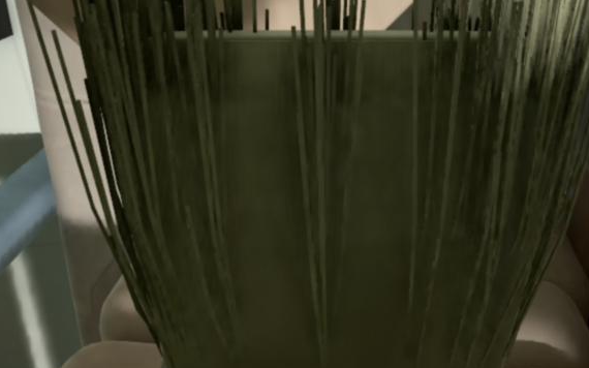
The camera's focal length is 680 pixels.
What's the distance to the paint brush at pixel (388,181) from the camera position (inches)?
2.4
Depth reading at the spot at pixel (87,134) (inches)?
2.4
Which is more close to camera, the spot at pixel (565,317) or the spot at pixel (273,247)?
spot at pixel (273,247)
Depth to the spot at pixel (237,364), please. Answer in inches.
2.7
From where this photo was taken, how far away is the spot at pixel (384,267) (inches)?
2.5
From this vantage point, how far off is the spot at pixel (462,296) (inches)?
2.5
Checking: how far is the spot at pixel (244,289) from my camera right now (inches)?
2.6
